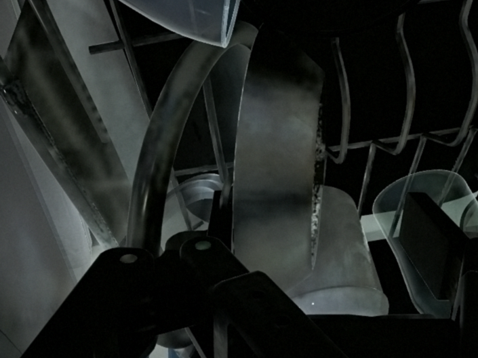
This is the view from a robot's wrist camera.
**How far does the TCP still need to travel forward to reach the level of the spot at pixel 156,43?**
10.9cm

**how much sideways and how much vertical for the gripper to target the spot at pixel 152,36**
Left: 6.5cm; up: 6.0cm

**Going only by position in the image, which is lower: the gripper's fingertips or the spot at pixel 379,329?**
The spot at pixel 379,329

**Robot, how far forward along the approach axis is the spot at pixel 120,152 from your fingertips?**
15.8cm

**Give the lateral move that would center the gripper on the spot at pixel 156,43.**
Left: 7.5cm

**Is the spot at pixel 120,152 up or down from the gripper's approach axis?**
Down

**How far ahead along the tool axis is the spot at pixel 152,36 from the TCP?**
5.0cm

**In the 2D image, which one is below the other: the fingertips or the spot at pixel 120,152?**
The fingertips

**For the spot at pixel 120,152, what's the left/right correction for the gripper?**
Left: 11.7cm

